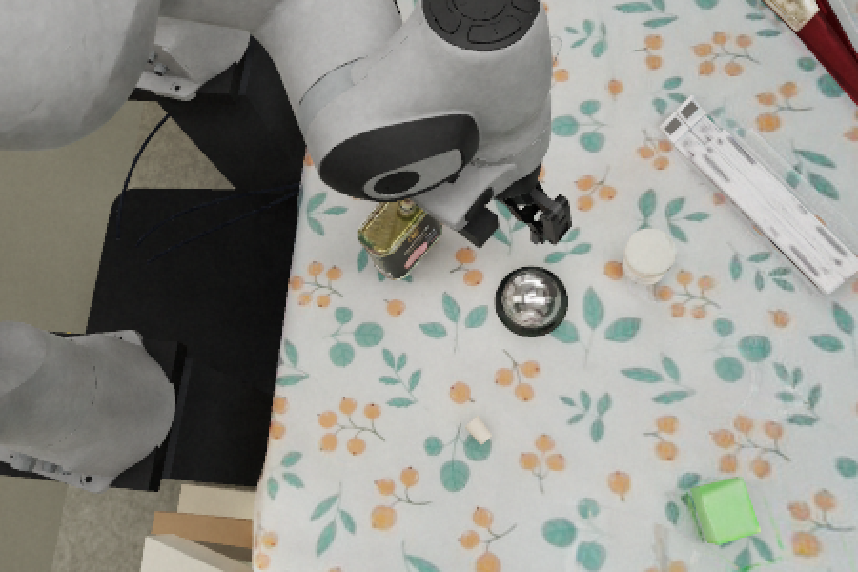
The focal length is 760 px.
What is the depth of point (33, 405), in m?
0.65
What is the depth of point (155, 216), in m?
1.59
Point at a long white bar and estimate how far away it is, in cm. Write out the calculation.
Location: (818, 260)
Opposite edges: (675, 111), (844, 281)
Apparent size = sqrt((844 - 675)**2 + (281 - 111)**2) = 240 px
Real size ~ 27.5 cm
Distance from the camera = focal length * real size / apparent size = 760 * 27.5 / 240 = 87.1 cm
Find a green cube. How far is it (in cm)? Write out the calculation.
Location: (738, 517)
Opposite edges: (699, 518), (751, 502)
Apparent size = sqrt((751 - 699)**2 + (518 - 502)**2) = 54 px
Real size ~ 5.6 cm
Distance from the camera = focal length * real size / apparent size = 760 * 5.6 / 54 = 78.8 cm
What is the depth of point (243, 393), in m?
1.07
